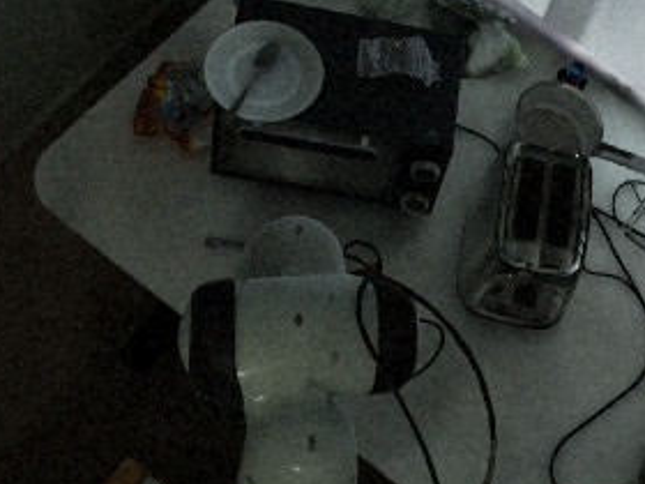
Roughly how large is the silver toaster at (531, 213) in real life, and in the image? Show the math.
Actual size ≈ 28.7 cm
Edges: (504, 324), (548, 145)
Size in the image = sqrt((548 - 504)^2 + (324 - 145)^2) = 184 px
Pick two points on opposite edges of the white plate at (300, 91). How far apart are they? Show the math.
Actual size ≈ 17.8 cm
Edges: (202, 71), (324, 71)
Size in the image = 324 - 202 = 122 px
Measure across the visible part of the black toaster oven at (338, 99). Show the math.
Actual size ≈ 28.8 cm
Edges: (321, 193), (355, 13)
Size in the image = sqrt((355 - 321)^2 + (193 - 13)^2) = 183 px
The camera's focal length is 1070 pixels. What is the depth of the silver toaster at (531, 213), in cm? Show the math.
Depth = focal length * actual size / size in the image = 1070 * 28.7 / 184 = 166.9 cm
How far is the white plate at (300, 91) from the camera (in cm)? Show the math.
Depth = focal length * actual size / size in the image = 1070 * 17.8 / 122 = 156.1 cm
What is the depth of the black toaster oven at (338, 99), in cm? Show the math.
Depth = focal length * actual size / size in the image = 1070 * 28.8 / 183 = 168.4 cm
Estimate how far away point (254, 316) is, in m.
0.931
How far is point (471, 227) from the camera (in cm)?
169.6
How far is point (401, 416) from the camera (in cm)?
160.9
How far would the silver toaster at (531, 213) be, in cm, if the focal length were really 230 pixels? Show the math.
Depth = focal length * actual size / size in the image = 230 * 28.7 / 184 = 35.9 cm
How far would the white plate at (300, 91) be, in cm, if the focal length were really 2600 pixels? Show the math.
Depth = focal length * actual size / size in the image = 2600 * 17.8 / 122 = 379.3 cm
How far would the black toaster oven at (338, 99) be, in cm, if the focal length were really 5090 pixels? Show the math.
Depth = focal length * actual size / size in the image = 5090 * 28.8 / 183 = 801.0 cm
